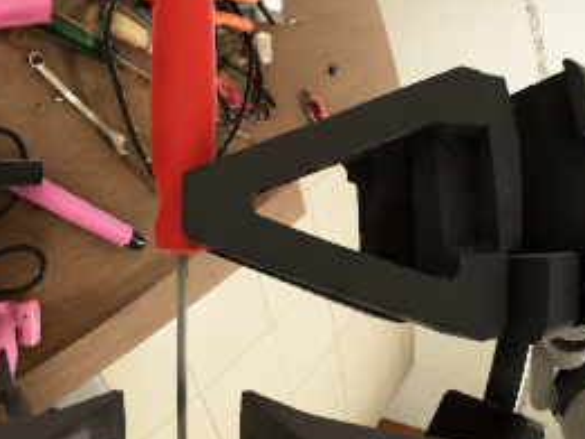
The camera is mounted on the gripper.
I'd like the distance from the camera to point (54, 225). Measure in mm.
approximately 278 mm
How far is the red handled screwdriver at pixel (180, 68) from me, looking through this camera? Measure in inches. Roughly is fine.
approximately 3 in
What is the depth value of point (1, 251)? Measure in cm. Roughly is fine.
approximately 24 cm
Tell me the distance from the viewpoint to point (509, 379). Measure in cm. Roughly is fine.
approximately 12 cm
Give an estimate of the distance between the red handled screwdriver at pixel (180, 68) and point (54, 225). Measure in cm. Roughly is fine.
approximately 25 cm
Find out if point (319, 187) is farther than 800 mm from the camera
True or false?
true
